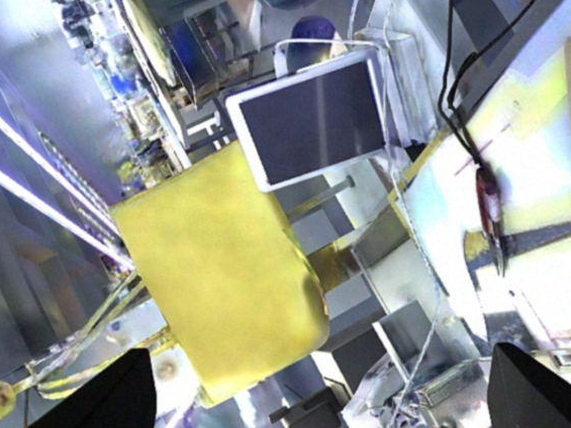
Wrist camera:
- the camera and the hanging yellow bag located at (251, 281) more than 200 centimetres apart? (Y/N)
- N
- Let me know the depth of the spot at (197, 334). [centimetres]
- The spot at (197, 334) sits about 111.5 centimetres away.
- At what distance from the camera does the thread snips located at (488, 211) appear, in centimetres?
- It's about 52.3 centimetres away.
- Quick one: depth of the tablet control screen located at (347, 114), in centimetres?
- Around 84.2 centimetres.
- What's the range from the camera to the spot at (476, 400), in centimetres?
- The camera is 63.0 centimetres from the spot at (476, 400).
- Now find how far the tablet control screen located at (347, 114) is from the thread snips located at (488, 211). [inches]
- 14.1 inches or so.
